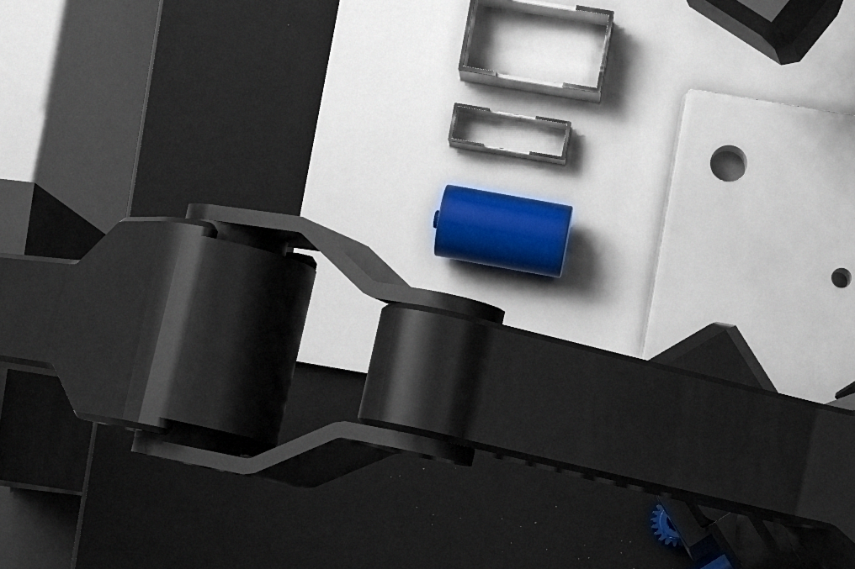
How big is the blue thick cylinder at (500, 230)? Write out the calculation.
True span ~ 6.3 cm
Edges: (433, 218), (567, 242)
Apparent span = sqrt((567 - 433)**2 + (242 - 218)**2) = 136 px
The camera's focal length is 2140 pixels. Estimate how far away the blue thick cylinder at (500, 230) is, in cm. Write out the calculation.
Distance = focal length * true span / apparent span = 2140 * 6.3 / 136 = 99.1 cm
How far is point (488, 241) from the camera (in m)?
0.96
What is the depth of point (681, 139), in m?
0.98
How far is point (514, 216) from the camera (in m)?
0.96
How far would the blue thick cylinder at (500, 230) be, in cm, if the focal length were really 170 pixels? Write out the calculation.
Distance = focal length * true span / apparent span = 170 * 6.3 / 136 = 7.9 cm
